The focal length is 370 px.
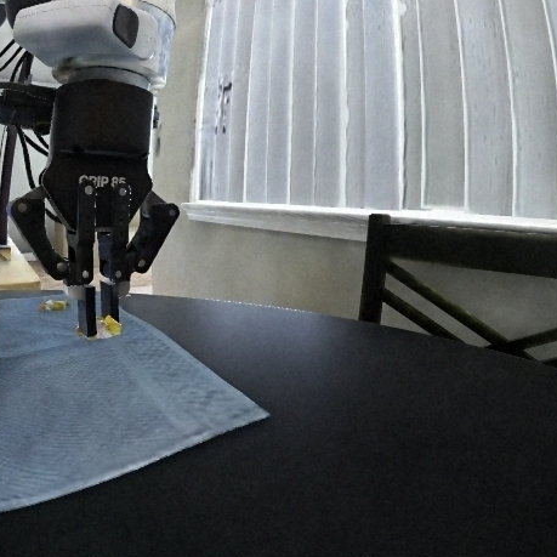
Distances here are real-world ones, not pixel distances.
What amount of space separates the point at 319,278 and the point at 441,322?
27.7 cm

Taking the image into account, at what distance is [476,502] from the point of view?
0.161 metres

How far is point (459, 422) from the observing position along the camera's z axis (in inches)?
9.56

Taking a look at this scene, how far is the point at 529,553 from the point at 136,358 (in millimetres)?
337

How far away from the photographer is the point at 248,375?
332 mm

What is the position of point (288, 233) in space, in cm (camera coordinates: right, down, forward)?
(2.2, -10.0, 82.3)

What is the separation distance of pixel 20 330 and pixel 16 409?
167mm

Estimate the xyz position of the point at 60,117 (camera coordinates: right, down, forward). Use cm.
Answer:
(-14.2, -9.6, 19.1)

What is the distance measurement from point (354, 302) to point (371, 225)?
0.211 m

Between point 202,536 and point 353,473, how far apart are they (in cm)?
9.6

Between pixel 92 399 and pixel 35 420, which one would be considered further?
pixel 92 399

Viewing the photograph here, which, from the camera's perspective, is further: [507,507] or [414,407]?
[414,407]

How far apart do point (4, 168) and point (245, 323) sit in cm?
85.1

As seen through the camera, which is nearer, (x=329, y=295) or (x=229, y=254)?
(x=329, y=295)

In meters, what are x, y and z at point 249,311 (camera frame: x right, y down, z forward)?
(-0.041, 0.047, 0.526)

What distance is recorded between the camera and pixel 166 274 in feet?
4.365

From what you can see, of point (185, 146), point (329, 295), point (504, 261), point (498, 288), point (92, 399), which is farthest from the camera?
point (185, 146)

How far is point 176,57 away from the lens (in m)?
1.155

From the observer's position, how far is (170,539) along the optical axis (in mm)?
146

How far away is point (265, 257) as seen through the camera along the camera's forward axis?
894 mm

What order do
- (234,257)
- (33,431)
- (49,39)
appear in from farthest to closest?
(234,257) → (33,431) → (49,39)

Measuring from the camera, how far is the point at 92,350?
13.22 inches

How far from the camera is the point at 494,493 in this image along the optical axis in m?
0.165
